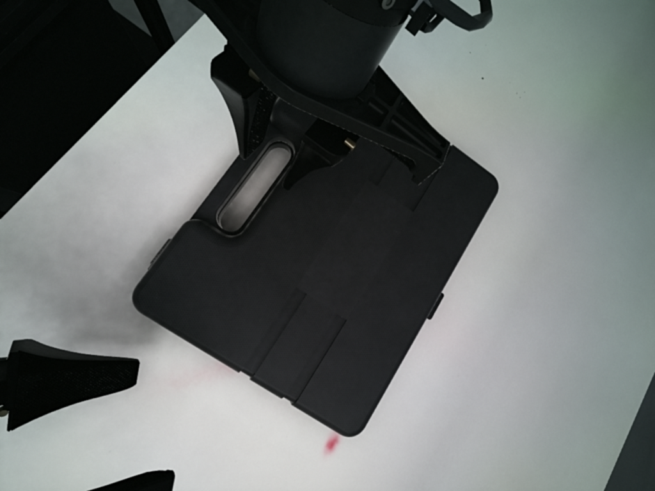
**What's the range from the camera to the point at 377,2?**
Around 101mm.

**The point at 315,99 vs the point at 205,263: is the first one farther from the camera?**
no

**Can you tell how far the point at 199,452 is from the camera?**
Close to 265mm.

**Find the distance between the point at 236,337 and the camera.**
The camera is 231mm from the point at 236,337.

